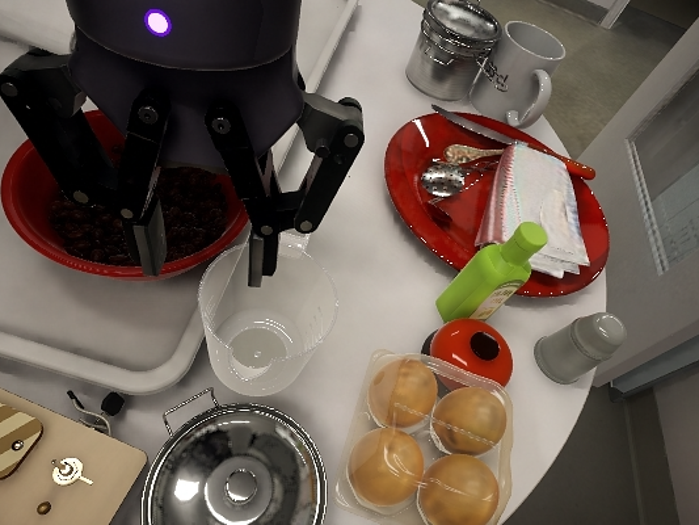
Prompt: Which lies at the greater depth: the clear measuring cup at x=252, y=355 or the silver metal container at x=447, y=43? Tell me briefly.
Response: The silver metal container is the farther one.

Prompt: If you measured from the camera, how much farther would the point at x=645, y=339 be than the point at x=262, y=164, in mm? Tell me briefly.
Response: Around 926mm, I think.

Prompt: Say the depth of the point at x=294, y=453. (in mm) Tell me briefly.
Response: It's about 269mm away.

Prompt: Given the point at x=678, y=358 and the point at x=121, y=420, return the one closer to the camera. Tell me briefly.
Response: I'd say the point at x=121, y=420.

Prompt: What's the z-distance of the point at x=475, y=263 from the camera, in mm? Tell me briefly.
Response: About 351mm from the camera.

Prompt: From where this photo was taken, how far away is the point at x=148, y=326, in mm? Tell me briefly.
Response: 329mm from the camera.

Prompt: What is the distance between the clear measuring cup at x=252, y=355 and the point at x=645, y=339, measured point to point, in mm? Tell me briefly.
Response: They're about 1133mm apart.

